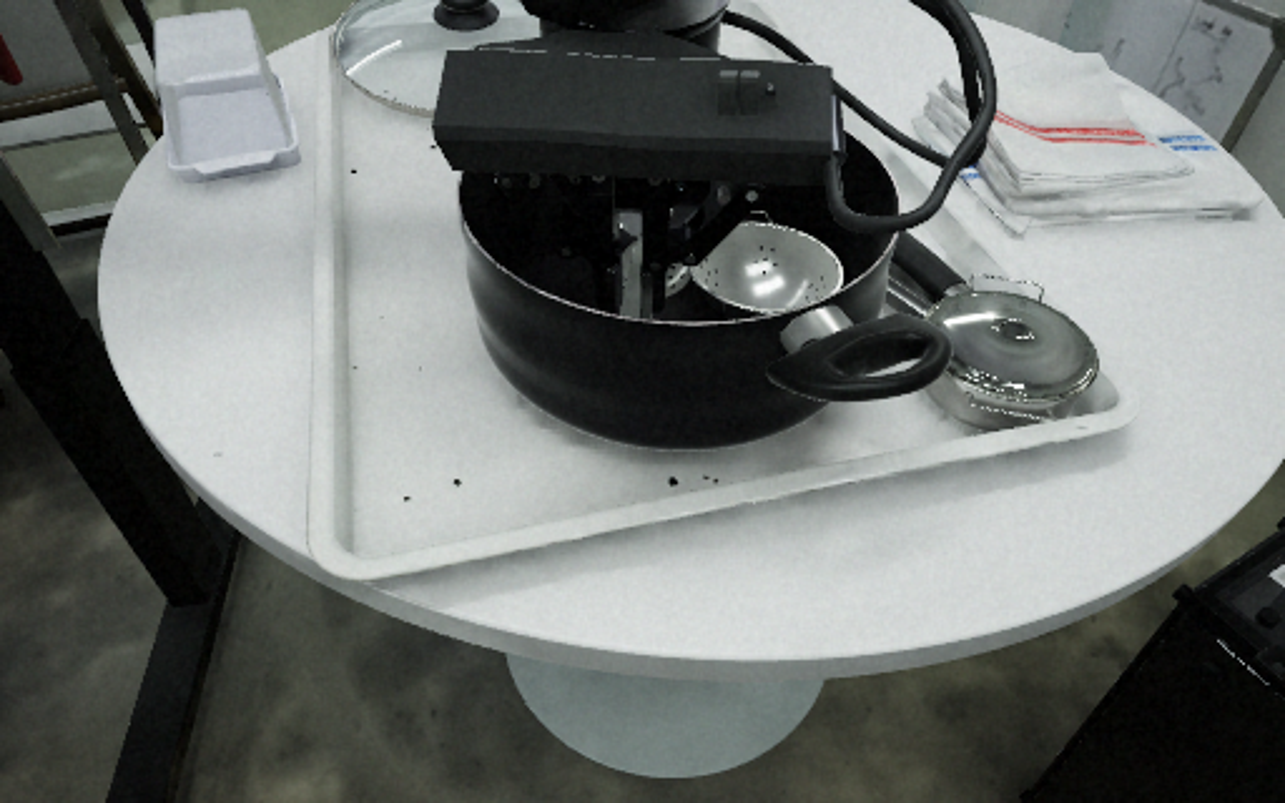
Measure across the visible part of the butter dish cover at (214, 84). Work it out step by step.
Real size ≈ 8.4 cm
Endpoints: (161, 98), (270, 71)
Size in pixels = √((270 - 161)² + (98 - 71)²) = 112 px
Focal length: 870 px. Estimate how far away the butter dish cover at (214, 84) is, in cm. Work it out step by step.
Distance from the camera = focal length × real size / size in pixels = 870 × 8.4 / 112 = 65.2 cm
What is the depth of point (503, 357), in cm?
47.0
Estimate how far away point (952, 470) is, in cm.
47.7
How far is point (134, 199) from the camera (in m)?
0.657
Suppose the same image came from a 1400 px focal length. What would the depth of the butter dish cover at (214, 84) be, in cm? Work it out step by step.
Distance from the camera = focal length × real size / size in pixels = 1400 × 8.4 / 112 = 105.0 cm
